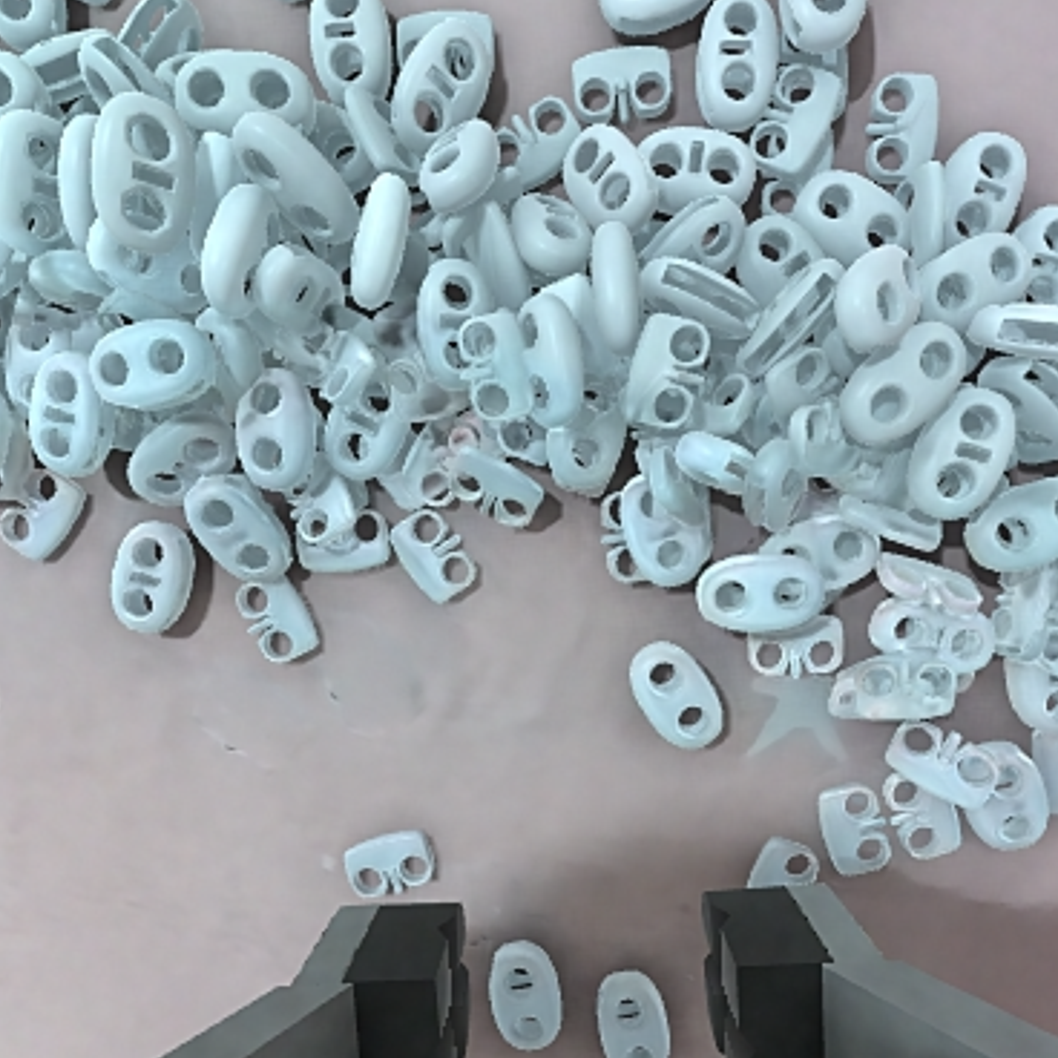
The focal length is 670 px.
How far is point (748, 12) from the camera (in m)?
0.119
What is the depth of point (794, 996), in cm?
6.5
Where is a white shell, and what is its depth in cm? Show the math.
Position in the image: (524, 1030)
Edges: (524, 940), (524, 1048)
Apparent size = 1048 - 940 = 108 px
Real size ≈ 2.2 cm
Distance = focal length * real size / apparent size = 670 * 2.2 / 108 = 13.6 cm
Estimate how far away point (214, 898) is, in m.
0.144
